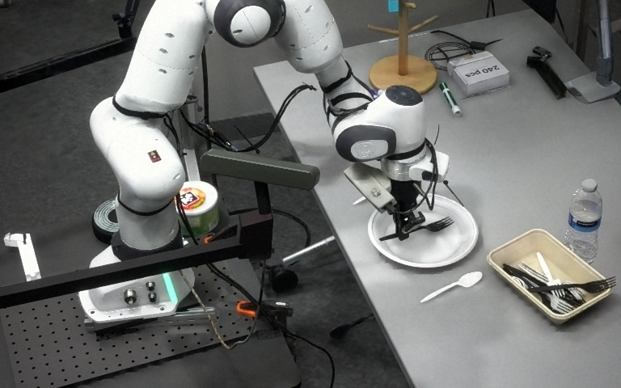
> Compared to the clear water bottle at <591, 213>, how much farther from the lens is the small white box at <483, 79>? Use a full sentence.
Measured from the camera, the small white box at <483, 79> sits behind the clear water bottle at <591, 213> by 0.54 metres.
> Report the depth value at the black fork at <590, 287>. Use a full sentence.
The black fork at <590, 287> appears at a camera distance of 2.41 metres.
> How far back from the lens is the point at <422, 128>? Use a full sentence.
The point at <422, 128> lies at roughly 2.35 metres from the camera.
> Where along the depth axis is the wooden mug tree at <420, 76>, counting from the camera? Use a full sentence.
The range from the camera to the wooden mug tree at <420, 76> is 3.00 metres.
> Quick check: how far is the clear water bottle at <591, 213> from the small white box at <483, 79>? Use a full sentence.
The distance separating the clear water bottle at <591, 213> and the small white box at <483, 79> is roughly 0.63 metres.
